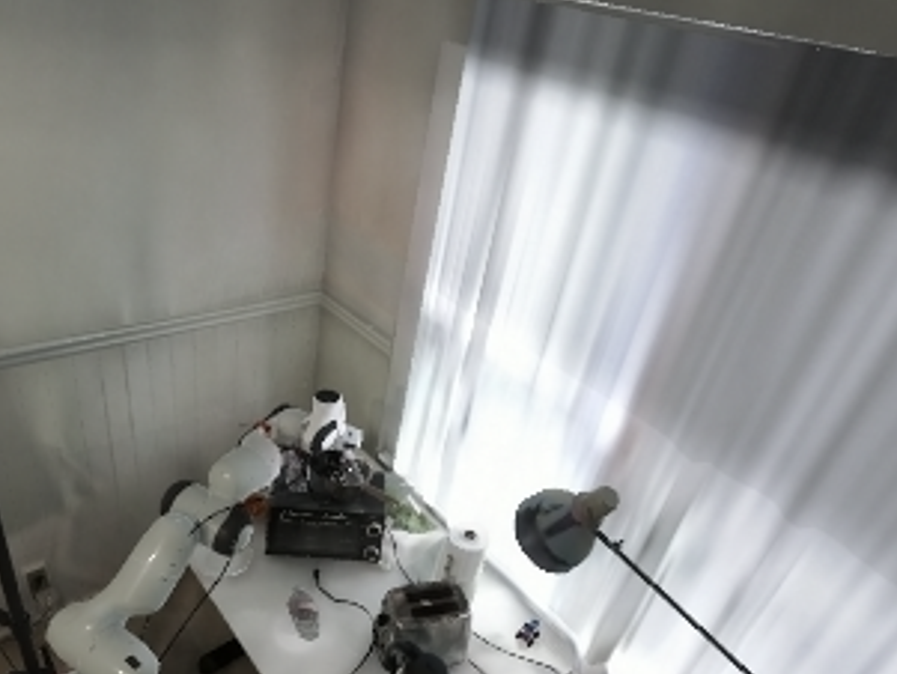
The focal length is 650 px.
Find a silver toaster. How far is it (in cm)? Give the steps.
Position in the image: (427, 615)
Edges: (372, 627), (470, 623)
Size in pixels = √((470 - 372)² + (627 - 623)²) = 98 px
Physical size ≈ 27.8 cm
Distance from the camera = focal length × physical size / size in pixels = 650 × 27.8 / 98 = 184.4 cm
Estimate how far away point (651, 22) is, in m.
1.314
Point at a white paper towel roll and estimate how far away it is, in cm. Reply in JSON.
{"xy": [469, 544], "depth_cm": 183.2}
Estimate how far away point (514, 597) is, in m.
2.057
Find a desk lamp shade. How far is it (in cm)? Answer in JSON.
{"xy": [567, 523], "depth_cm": 149.0}
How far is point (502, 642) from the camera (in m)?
1.907
